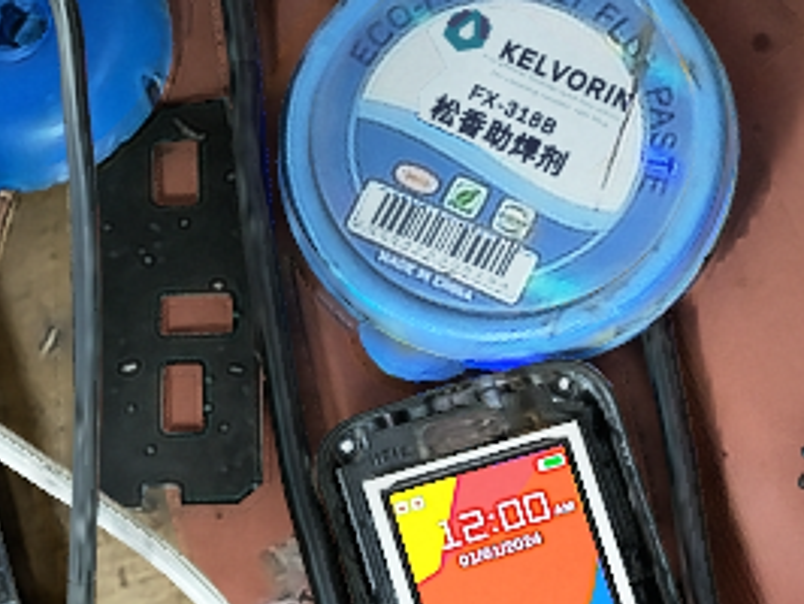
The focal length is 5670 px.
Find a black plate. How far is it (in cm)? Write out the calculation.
Position in the image: (131, 457)
Edges: (175, 105), (182, 507)
Span in the image = √((182 - 175)² + (507 - 105)²) = 402 px
Real span ≈ 6.9 cm
Distance from the camera = focal length · real span / span in the image = 5670 · 6.9 / 402 = 97.3 cm
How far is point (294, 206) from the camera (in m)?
0.912
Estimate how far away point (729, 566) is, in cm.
90.8
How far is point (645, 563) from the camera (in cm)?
90.0
